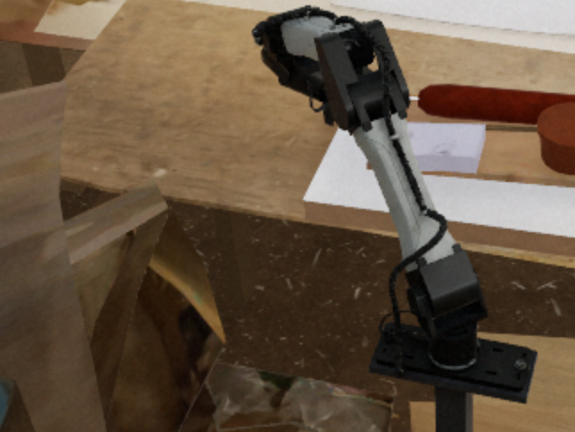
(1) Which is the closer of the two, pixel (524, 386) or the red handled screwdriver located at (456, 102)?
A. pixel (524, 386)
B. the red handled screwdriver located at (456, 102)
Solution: A.
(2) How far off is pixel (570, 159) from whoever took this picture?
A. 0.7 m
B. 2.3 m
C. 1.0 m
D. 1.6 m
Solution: D.
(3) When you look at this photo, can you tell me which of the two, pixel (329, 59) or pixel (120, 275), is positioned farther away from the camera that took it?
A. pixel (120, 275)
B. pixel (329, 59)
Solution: A.
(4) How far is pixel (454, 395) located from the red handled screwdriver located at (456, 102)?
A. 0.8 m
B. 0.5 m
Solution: B.
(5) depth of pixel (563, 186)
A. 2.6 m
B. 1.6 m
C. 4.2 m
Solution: B.
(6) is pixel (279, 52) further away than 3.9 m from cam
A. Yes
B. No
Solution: B.
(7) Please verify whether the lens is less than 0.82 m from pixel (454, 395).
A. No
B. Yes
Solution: A.
